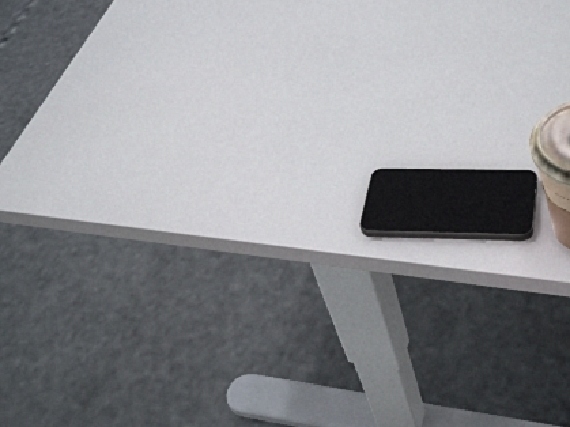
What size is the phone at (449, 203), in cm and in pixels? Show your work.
Physical size ≈ 17.0 cm
Opposite edges: (364, 201), (535, 205)
Apparent size = sqrt((535 - 364)^2 + (205 - 201)^2) = 171 px
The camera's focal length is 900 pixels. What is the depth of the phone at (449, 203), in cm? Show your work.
Distance = focal length * physical size / apparent size = 900 * 17.0 / 171 = 89.5 cm
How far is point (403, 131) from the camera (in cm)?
97.3
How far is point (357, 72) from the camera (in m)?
1.043
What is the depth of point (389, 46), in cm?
106.3
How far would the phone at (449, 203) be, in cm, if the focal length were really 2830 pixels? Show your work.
Distance = focal length * physical size / apparent size = 2830 * 17.0 / 171 = 281.3 cm
